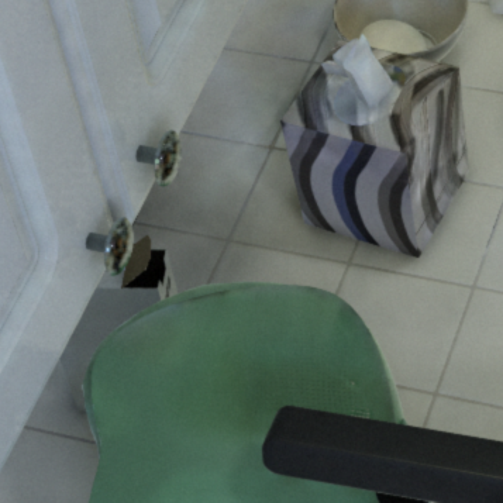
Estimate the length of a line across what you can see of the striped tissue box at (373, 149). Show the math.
Physical size ≈ 16.7 cm
Opposite edges: (347, 236), (402, 53)
Size in pixels = √((402 - 347)² + (236 - 53)²) = 191 px
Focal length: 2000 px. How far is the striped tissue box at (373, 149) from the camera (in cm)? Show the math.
Depth = focal length × physical size / size in pixels = 2000 × 16.7 / 191 = 174.9 cm
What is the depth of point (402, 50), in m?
1.87
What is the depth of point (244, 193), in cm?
178.4
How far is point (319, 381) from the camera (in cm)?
135.8
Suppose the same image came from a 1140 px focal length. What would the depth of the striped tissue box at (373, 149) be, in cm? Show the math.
Depth = focal length × physical size / size in pixels = 1140 × 16.7 / 191 = 99.7 cm
